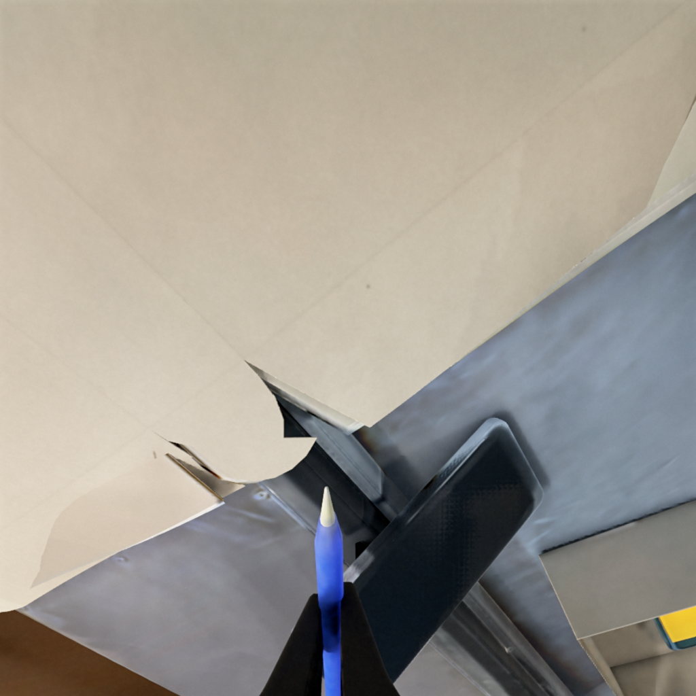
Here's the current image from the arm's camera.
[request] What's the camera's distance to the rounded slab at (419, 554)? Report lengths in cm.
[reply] roughly 22.0 centimetres
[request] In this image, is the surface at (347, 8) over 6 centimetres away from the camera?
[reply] yes
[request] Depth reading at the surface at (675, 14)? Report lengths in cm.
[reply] roughly 13.1 centimetres
